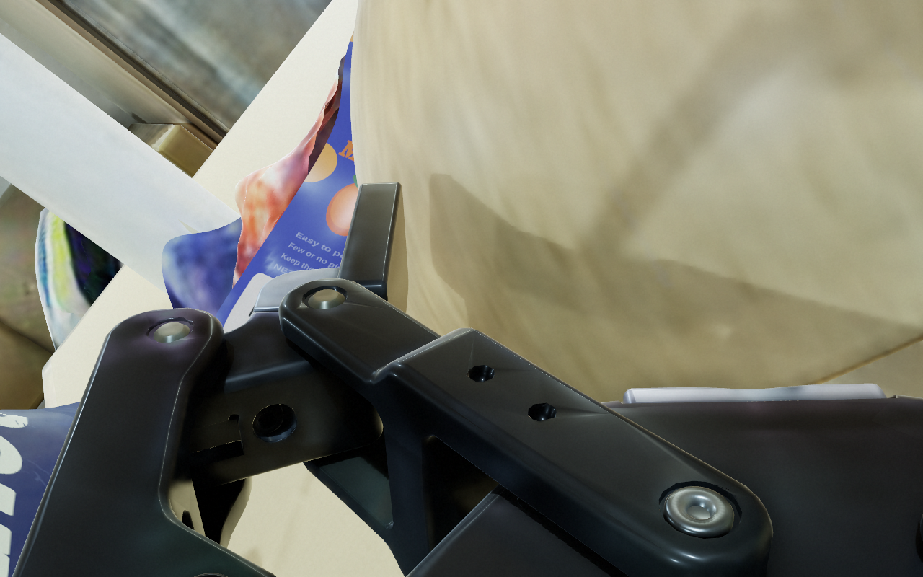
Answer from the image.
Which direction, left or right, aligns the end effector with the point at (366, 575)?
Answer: left
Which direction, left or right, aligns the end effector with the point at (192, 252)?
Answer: left
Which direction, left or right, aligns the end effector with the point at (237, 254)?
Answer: left
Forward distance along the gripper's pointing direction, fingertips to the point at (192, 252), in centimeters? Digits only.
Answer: 30.9
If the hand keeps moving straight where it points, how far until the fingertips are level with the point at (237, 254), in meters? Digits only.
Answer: 0.312
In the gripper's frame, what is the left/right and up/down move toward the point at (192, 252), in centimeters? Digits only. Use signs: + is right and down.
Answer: -19.5, 18.1
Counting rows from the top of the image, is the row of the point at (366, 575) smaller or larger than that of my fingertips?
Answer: larger
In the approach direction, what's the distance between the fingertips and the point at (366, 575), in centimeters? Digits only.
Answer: 10.2
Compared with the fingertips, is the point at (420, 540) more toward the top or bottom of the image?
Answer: bottom
